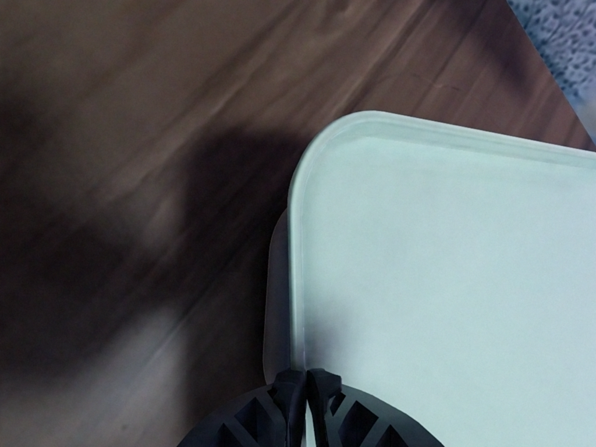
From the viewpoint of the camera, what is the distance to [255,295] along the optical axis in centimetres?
22.6

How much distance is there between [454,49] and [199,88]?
8.75 inches

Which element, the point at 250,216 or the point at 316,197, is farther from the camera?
the point at 250,216

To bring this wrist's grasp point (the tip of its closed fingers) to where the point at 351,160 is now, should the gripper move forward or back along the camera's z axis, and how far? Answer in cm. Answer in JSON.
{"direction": "forward", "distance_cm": 2.0}

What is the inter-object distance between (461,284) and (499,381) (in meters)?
0.046

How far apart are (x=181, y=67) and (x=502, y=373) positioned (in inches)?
8.50

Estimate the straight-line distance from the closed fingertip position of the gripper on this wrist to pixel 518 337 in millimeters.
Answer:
111

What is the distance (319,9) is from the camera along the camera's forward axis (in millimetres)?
262

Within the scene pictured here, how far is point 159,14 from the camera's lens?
0.694ft

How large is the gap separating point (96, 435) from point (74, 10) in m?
0.204

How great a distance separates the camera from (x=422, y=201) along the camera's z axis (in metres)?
0.150

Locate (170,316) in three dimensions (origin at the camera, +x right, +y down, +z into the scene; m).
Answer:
(-0.066, 0.048, 0.203)

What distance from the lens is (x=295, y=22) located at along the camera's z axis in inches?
9.94

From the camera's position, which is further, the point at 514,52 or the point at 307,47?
the point at 514,52

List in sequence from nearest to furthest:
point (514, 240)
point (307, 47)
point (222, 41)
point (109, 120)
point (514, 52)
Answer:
point (514, 240), point (109, 120), point (222, 41), point (307, 47), point (514, 52)

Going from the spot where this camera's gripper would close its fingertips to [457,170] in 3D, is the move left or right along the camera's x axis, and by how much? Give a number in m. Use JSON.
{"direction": "right", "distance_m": 0.065}

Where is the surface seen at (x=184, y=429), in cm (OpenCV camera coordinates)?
(-5.8, 10.6, 20.3)

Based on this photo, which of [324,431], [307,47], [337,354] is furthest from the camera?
[307,47]

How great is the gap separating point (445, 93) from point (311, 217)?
244mm

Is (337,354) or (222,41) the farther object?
(222,41)

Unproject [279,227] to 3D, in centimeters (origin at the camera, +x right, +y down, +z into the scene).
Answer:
(-1.0, 0.2, 21.6)

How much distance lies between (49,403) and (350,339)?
0.143 m

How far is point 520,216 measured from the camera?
17.8 centimetres

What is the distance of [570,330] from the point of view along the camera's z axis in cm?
19.1

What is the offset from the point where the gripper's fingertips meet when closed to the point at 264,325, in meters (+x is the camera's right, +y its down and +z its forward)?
(-0.019, 0.006, 0.107)

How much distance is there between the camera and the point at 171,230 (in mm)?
207

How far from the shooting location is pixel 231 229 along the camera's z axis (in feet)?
0.729
